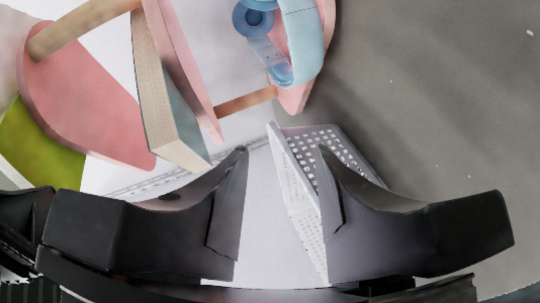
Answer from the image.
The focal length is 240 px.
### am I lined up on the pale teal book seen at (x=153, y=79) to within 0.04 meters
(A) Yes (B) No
B

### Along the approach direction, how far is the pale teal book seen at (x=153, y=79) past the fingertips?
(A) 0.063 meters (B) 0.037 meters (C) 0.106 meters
A

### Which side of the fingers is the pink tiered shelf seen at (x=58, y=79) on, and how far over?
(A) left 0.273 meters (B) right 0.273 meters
A

